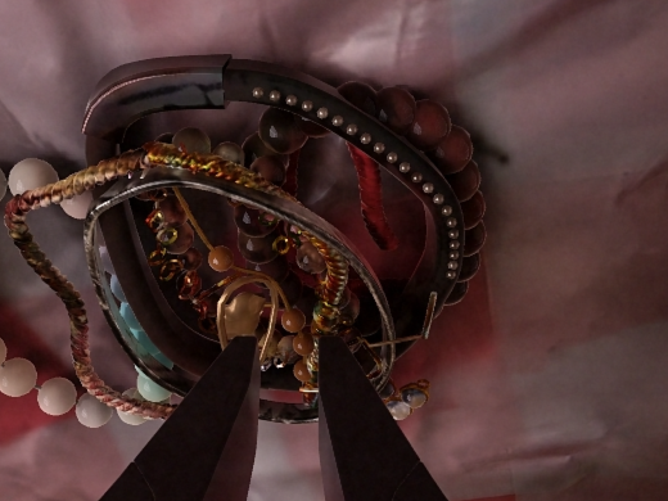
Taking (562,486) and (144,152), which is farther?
(562,486)

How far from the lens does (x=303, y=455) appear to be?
210 millimetres

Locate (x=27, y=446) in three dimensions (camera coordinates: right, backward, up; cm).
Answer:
(-8.3, -20.4, -5.3)

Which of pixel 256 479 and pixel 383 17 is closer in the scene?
pixel 383 17

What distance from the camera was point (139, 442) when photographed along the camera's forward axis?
204 millimetres

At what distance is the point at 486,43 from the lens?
13.2 centimetres

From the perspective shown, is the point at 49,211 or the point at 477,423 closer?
the point at 49,211

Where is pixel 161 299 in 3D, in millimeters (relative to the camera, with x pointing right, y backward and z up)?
(-37, -161, -11)

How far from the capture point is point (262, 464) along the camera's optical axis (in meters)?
0.212

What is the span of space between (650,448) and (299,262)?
0.410 feet

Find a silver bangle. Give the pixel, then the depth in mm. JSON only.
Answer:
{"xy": [271, 207], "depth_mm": 132}

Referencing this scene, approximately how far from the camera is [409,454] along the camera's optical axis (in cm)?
9.7

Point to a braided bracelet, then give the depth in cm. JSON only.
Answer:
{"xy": [219, 166], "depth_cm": 13.3}

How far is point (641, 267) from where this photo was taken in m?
0.167

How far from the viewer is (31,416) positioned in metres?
0.198

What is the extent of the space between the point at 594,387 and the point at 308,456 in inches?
3.09

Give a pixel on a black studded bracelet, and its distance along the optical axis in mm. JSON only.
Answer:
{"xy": [181, 85], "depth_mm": 128}

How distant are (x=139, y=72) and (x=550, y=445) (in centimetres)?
14.7

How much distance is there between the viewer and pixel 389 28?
0.131 m

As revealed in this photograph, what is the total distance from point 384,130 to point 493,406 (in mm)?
98
